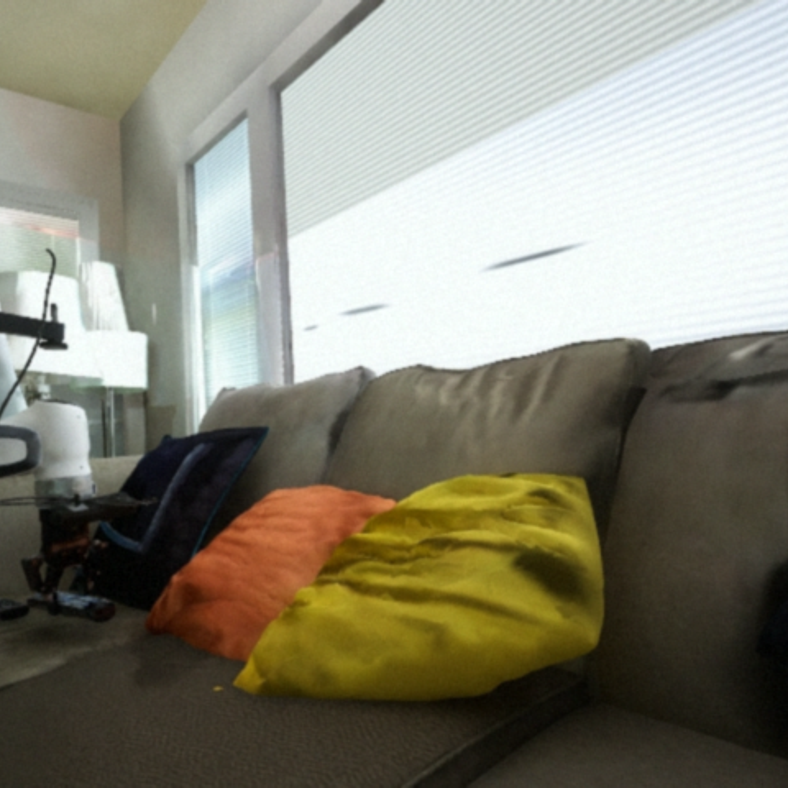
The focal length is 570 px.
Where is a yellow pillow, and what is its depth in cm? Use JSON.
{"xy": [501, 544], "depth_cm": 61.4}
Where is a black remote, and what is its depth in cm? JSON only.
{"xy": [77, 603], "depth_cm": 93.1}
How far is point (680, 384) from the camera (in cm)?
70.1
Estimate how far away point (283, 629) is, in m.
0.666
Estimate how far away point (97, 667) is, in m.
0.773
